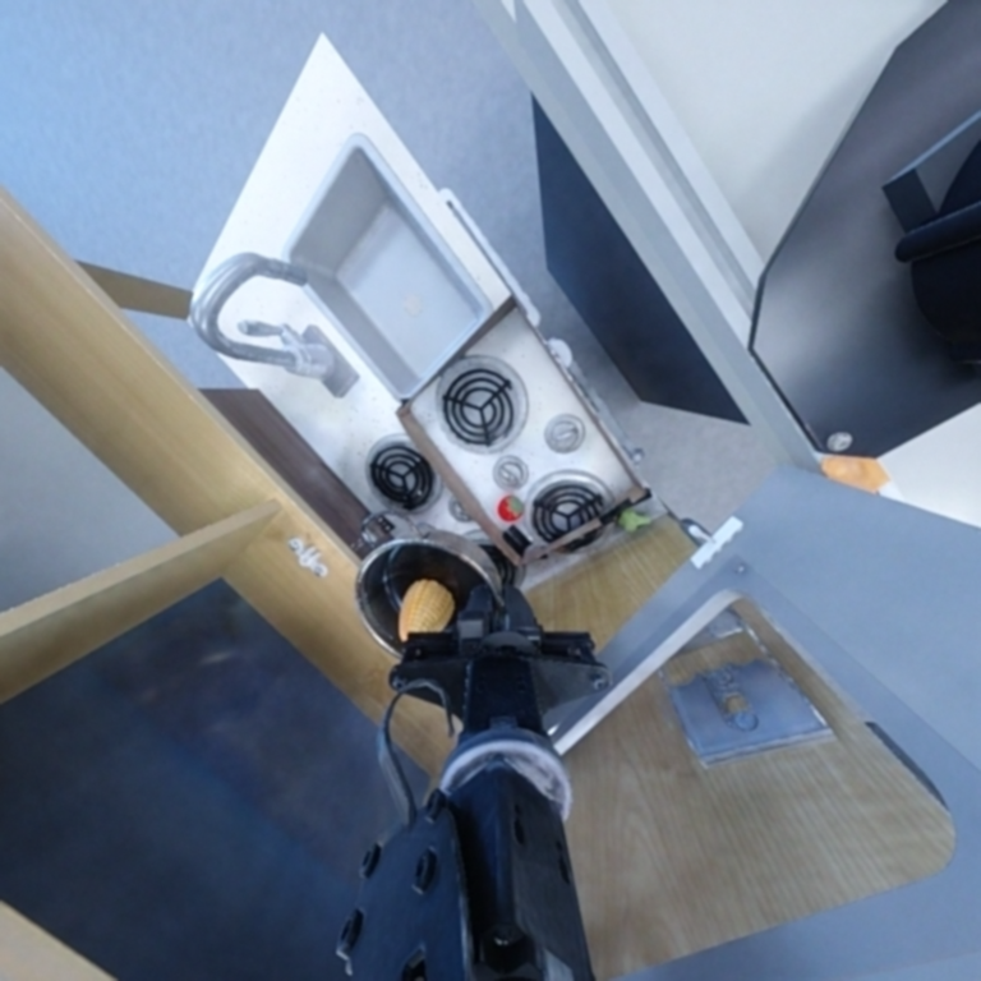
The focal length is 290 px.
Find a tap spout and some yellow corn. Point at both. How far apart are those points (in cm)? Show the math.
Tap spout: at (239, 266), depth ~ 25.5 cm
Yellow corn: at (425, 597), depth ~ 19.4 cm
Offset in the image plane ~ 31.8 cm
Depth offset = 25.5 - 19.4 = 6.1 cm
Total distance = sqrt(offset in the image plane**2 + depth offset**2) = sqrt(31.8**2 + 6.1**2) = 32.4 cm
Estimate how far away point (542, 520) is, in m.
0.44
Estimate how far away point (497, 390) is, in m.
0.40
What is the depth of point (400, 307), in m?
0.45
